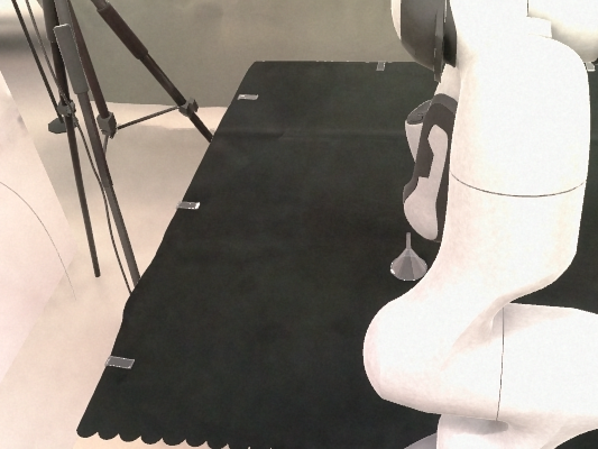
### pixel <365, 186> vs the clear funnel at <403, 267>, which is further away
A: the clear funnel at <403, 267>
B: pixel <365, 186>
B

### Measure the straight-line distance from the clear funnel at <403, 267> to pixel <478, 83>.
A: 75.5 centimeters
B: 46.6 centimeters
A

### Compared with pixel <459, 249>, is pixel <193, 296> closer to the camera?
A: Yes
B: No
B

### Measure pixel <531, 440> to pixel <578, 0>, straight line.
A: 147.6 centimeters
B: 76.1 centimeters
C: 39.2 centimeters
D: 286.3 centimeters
C

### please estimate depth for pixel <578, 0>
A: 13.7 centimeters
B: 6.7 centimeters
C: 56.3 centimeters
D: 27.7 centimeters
C

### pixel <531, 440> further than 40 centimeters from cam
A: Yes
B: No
A

